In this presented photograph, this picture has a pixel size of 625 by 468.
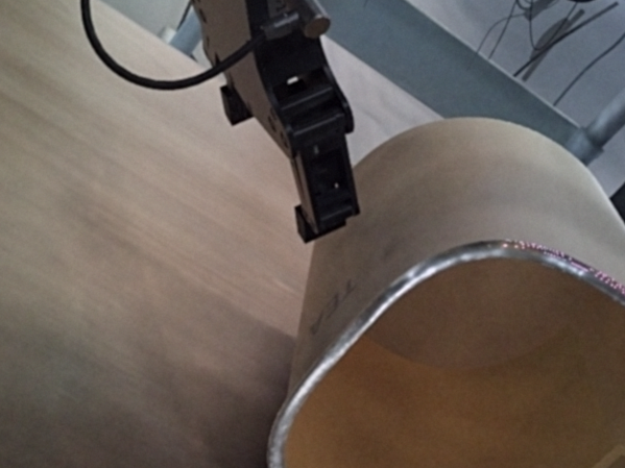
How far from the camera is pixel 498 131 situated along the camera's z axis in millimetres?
479

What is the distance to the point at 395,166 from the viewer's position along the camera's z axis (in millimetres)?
468

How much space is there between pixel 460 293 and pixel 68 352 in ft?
0.611

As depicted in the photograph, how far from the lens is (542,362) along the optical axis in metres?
0.545

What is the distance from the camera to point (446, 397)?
0.544 metres

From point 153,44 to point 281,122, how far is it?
31.5cm

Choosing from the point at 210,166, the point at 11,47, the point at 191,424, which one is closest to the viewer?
the point at 191,424

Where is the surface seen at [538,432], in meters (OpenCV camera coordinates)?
(0.098, 0.086, 0.514)

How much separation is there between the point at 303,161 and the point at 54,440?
12.7cm

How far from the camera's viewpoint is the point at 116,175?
0.551 meters

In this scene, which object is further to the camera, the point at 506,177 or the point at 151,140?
the point at 151,140

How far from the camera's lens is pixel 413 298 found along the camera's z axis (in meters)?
0.536

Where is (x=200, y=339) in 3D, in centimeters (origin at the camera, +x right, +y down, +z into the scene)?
(-4.7, 4.4, 49.6)

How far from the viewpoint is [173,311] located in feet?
1.636

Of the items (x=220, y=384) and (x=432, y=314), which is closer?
(x=220, y=384)

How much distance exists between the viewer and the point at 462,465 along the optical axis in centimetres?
51.0

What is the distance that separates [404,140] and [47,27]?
0.760ft

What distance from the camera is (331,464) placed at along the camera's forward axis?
0.463 m

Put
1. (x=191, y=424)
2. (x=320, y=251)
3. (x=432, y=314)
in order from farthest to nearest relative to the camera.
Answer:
(x=432, y=314) > (x=320, y=251) > (x=191, y=424)

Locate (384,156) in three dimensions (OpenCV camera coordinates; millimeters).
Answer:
(30, -32, 485)

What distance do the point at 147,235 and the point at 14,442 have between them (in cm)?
16.3

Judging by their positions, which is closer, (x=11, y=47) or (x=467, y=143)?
(x=467, y=143)

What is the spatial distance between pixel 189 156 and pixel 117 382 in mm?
197
